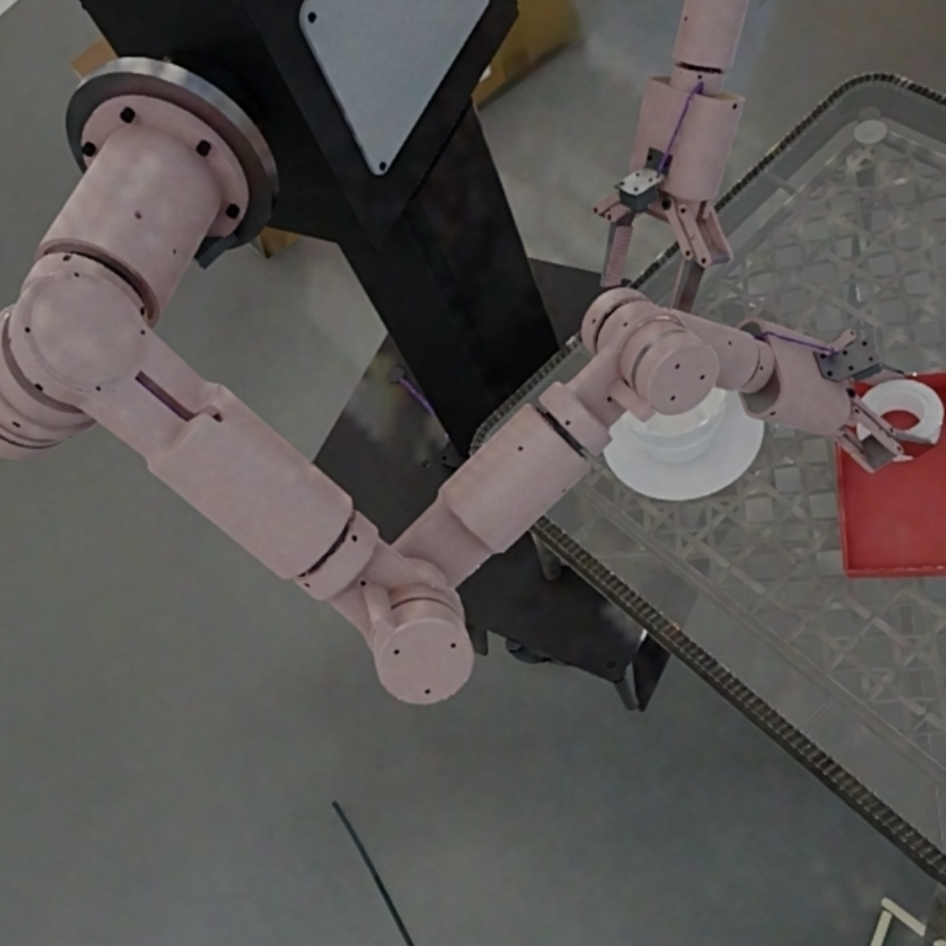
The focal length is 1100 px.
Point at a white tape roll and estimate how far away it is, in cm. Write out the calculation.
Position in the image: (926, 409)
Edges: (875, 386), (941, 422)
Size in the image = sqrt((941 - 875)**2 + (422 - 386)**2) = 75 px
Physical size ~ 6.5 cm
Depth = focal length * physical size / size in the image = 1100 * 6.5 / 75 = 95.3 cm
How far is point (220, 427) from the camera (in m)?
0.691
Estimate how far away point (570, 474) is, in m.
0.790
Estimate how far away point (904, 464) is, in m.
1.004
